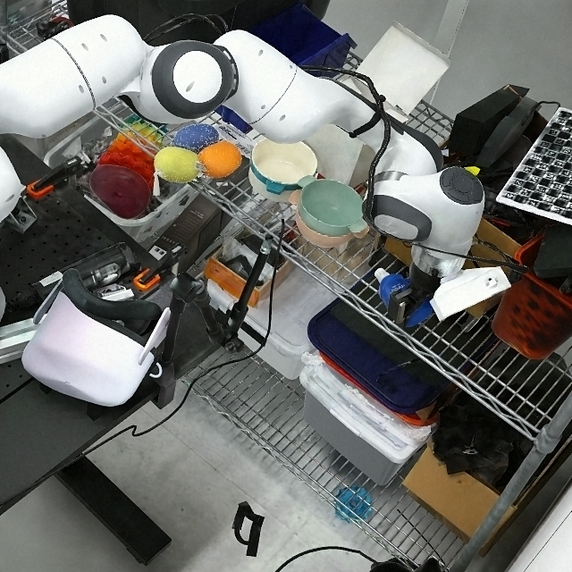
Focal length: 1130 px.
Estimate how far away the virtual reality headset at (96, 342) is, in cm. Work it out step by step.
True size ≈ 19.5 cm
Edge pixels: (34, 316), (150, 365)
Apparent size = sqrt((150 - 34)^2 + (365 - 316)^2) = 126 px
Distance from the camera = focal length * true size / apparent size = 1130 * 19.5 / 126 = 174.9 cm
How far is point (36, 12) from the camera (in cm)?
232.8
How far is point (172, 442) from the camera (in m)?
2.602
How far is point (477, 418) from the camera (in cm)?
231.0
